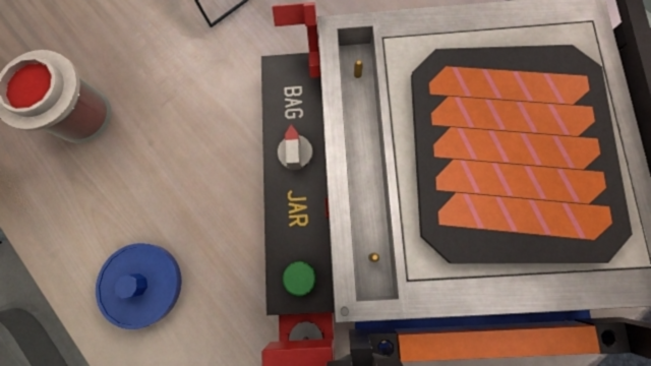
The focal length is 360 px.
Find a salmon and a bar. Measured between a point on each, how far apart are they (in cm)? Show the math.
Salmon: at (534, 124), depth: about 23.5 cm
Bar: at (488, 341), depth: about 22.7 cm
Gap in the image plane: about 14.2 cm
Depth gap = 23.5 - 22.7 = 0.8 cm
Total distance = sqrt(gap in the image plane^2 + depth gap^2) = sqrt(14.2^2 + 0.8^2) = 14.2 cm
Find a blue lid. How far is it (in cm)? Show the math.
Pixel: (148, 294)
Edge pixels: (95, 286), (180, 286)
Size in pixels = 180 - 95 = 85 px
True size: about 7.2 cm
Depth = focal length * true size / size in pixels = 360 * 7.2 / 85 = 30.5 cm
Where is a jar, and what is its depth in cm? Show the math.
Pixel: (77, 115)
Edge pixels: (46, 130), (64, 57)
Size in pixels = sqrt((64 - 46)^2 + (130 - 57)^2) = 75 px
True size: about 6.4 cm
Depth = focal length * true size / size in pixels = 360 * 6.4 / 75 = 30.7 cm
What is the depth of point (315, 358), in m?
0.220
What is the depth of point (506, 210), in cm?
22.4
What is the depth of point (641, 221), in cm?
22.6
